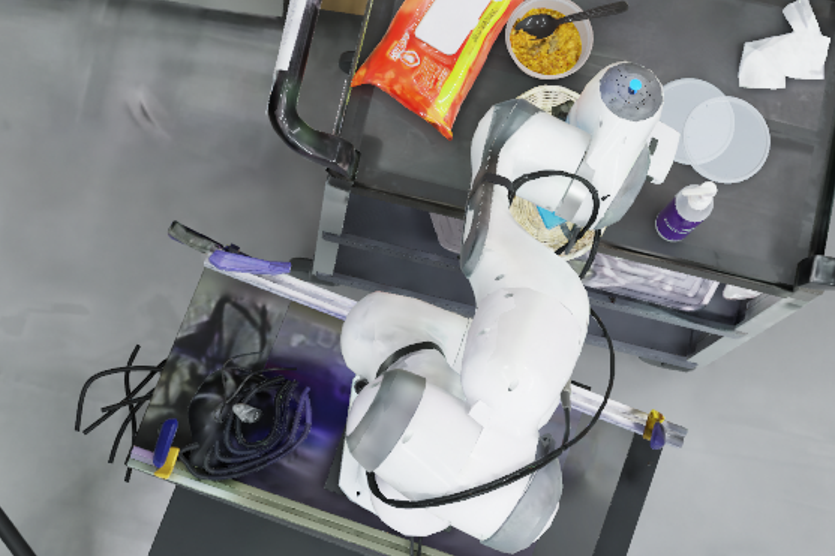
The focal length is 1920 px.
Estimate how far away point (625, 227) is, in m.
2.558
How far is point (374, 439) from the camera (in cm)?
180.2
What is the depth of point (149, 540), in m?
3.245
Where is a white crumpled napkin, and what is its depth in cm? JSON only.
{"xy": [789, 53], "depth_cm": 259.4}
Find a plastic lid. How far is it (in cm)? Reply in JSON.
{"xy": [744, 137], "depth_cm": 258.0}
